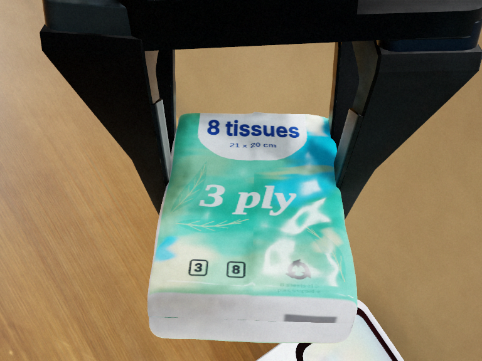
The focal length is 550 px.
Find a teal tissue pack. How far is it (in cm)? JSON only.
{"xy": [274, 271], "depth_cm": 13.0}
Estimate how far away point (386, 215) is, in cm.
48.8
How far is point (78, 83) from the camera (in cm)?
11.8
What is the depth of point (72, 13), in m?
0.11
